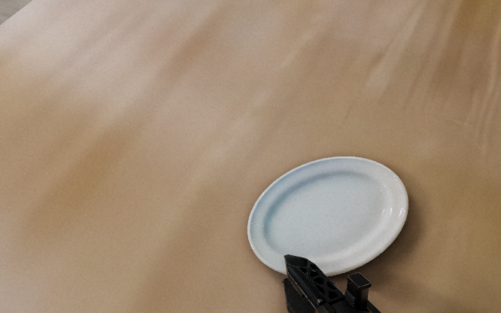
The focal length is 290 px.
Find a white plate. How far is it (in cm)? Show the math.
Pixel: (338, 196)
Endpoints: (249, 243), (406, 191)
Span in pixels = sqrt((406 - 249)^2 + (243 - 191)^2) = 165 px
Actual span: about 17.7 cm
Distance from the camera = focal length * actual span / span in pixels = 290 * 17.7 / 165 = 31.1 cm
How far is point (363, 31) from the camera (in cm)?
47.4
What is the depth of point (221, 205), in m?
0.366
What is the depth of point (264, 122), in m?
0.420
